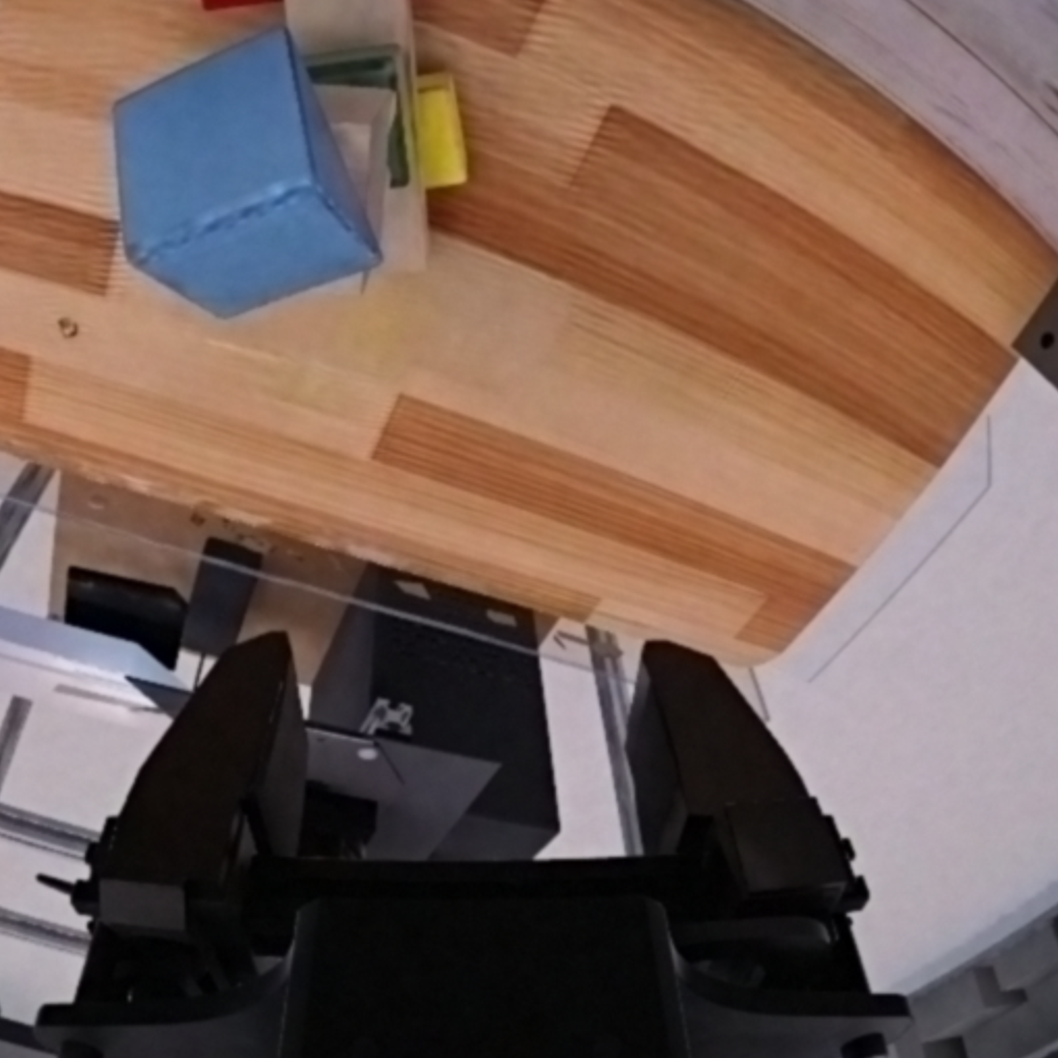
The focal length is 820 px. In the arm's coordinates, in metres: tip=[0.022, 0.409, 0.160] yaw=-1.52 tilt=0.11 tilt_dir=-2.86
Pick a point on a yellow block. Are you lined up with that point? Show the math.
Yellow block: pixel (440, 100)
Where the gripper would land: (449, 286)
Offset right in the image ≈ -0.003 m
Offset up in the image ≈ 0.066 m
Image right, in the arm's axes = (cos(yaw), sin(yaw)) = (cos(-1.52), sin(-1.52)) = (0.051, -0.999)
Image up, in the arm's axes = (-sin(yaw), cos(yaw)) = (0.999, 0.051)
Move = offset right * image right + offset up * image up = -0.003 * (0.051, -0.999) + 0.066 * (0.999, 0.051) = (0.066, 0.006) m
New position = tip + move = (0.022, 0.409) + (0.066, 0.006) = (0.088, 0.415) m
Length of the move = sqrt(0.066^2 + 0.006^2) = 0.066 m
Lined up (within 0.02 m)? 0.066 >= 0.02, so no
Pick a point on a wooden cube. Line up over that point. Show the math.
Wooden cube: pixel (366, 113)
Where the gripper would land: (449, 286)
Offset right in the image ≈ -0.015 m
Offset up in the image ≈ 0.079 m
Image right, in the arm's axes = (cos(yaw), sin(yaw)) = (cos(-1.52), sin(-1.52)) = (0.051, -0.999)
Image up, in the arm's axes = (-sin(yaw), cos(yaw)) = (0.999, 0.051)
Move = offset right * image right + offset up * image up = -0.015 * (0.051, -0.999) + 0.079 * (0.999, 0.051) = (0.078, 0.019) m
New position = tip + move = (0.022, 0.409) + (0.078, 0.019) = (0.100, 0.428) m
Length of the move = sqrt(0.078^2 + 0.019^2) = 0.080 m
Lined up before the move (within 0.02 m)? 0.080 >= 0.02, so no
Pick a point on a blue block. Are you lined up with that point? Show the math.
Blue block: pixel (220, 206)
Where the gripper would land: (449, 286)
Offset right in the image ≈ -0.032 m
Offset up in the image ≈ 0.072 m
Image right, in the arm's axes = (cos(yaw), sin(yaw)) = (cos(-1.52), sin(-1.52)) = (0.051, -0.999)
Image up, in the arm's axes = (-sin(yaw), cos(yaw)) = (0.999, 0.051)
Move = offset right * image right + offset up * image up = -0.032 * (0.051, -0.999) + 0.072 * (0.999, 0.051) = (0.070, 0.036) m
New position = tip + move = (0.022, 0.409) + (0.070, 0.036) = (0.092, 0.445) m
Length of the move = sqrt(0.070^2 + 0.036^2) = 0.079 m
Lined up (within 0.02 m)? 0.079 >= 0.02, so no
